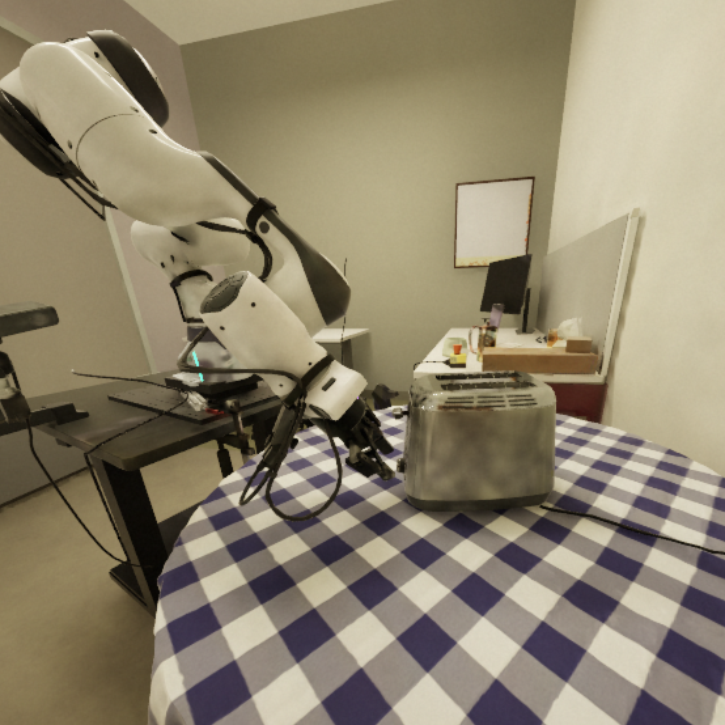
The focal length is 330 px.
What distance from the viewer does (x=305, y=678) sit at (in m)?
0.255

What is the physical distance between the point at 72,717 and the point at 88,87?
1426 mm

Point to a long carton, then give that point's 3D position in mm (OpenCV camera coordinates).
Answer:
(524, 363), at (681, 34, 1269)

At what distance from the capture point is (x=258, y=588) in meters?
0.366

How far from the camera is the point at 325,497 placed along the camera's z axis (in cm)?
53.7

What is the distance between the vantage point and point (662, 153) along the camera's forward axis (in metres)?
1.003

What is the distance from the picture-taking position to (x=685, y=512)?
0.390 metres

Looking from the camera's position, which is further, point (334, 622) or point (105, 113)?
point (105, 113)

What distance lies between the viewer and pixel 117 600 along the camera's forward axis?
1.264m

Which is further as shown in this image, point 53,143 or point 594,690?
point 53,143

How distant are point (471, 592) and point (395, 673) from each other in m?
0.118

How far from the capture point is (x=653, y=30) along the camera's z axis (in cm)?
118.9

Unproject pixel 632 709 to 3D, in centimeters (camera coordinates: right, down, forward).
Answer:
(21.7, 28.0, 18.4)

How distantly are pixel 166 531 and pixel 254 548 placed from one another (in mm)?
1139

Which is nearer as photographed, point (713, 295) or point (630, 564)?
point (630, 564)

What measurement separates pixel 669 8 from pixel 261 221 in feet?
4.990

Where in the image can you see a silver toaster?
(475, 415)

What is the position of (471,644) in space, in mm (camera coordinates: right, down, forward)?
(108, 276, 258)

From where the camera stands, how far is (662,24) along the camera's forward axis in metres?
1.125
